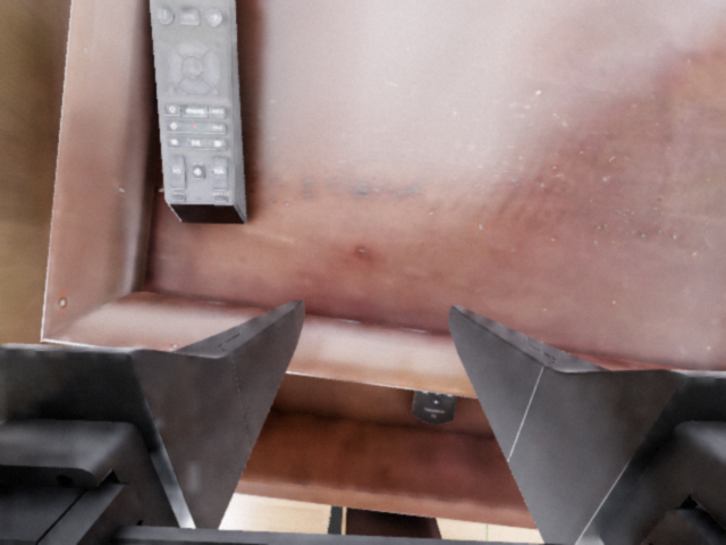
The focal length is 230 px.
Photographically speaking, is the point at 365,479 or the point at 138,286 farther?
the point at 365,479

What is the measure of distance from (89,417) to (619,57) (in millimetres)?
312

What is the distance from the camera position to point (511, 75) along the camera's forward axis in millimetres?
159

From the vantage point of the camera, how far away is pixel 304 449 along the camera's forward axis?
0.238 metres

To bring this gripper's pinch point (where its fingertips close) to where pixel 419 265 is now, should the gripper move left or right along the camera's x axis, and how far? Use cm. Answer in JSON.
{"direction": "right", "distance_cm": 3.4}

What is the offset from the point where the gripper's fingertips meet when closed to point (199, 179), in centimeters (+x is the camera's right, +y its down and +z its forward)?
(-10.8, -7.7, 3.0)

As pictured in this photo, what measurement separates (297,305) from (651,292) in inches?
9.81

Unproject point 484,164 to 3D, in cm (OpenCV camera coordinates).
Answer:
(8.6, -7.7, 16.1)

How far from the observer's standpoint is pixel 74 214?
132 millimetres

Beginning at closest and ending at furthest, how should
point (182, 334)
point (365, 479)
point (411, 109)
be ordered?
point (182, 334) → point (411, 109) → point (365, 479)

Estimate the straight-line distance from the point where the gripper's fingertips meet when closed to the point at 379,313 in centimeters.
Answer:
5.4

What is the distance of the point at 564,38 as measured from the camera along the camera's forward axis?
0.521ft

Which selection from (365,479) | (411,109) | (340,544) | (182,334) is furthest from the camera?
(365,479)

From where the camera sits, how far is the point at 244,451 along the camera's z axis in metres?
0.067

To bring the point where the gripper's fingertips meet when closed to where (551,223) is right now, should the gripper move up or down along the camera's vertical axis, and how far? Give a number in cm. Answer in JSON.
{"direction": "up", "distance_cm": 5.5}

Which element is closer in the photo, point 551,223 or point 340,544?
point 340,544

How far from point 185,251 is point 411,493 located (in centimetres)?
27.7

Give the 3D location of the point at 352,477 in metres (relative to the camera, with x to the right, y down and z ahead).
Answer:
(-0.010, 0.192, 0.214)

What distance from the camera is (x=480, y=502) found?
20.8 cm

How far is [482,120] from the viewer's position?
0.160 m

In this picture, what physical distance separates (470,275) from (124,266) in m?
0.231

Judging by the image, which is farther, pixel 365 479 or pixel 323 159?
pixel 365 479

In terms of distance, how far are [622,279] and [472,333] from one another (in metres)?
0.168

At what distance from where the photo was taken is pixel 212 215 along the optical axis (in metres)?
0.149

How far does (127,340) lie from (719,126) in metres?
0.422

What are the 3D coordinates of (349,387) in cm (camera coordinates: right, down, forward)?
(-1.7, 14.7, 29.0)

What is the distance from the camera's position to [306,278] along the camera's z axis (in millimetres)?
162
